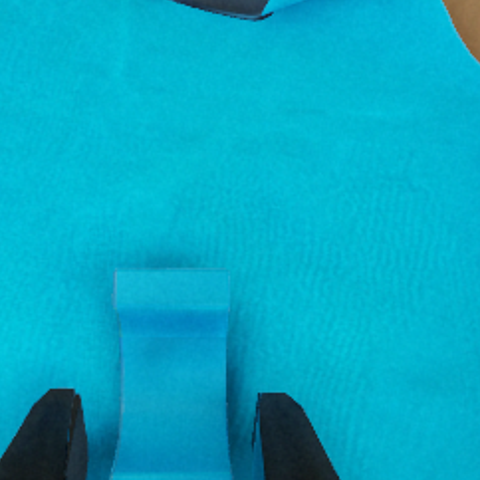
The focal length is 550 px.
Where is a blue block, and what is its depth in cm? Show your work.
Pixel: (155, 312)
Opposite edges: (121, 389), (225, 389)
Apparent size = 225 − 121 = 104 px
Actual size ≈ 2.9 cm
Depth = focal length × actual size ÷ apparent size = 550 × 2.9 ÷ 104 = 15.3 cm
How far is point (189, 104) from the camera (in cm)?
17.9
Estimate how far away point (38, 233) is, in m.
0.172
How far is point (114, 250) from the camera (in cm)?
16.8
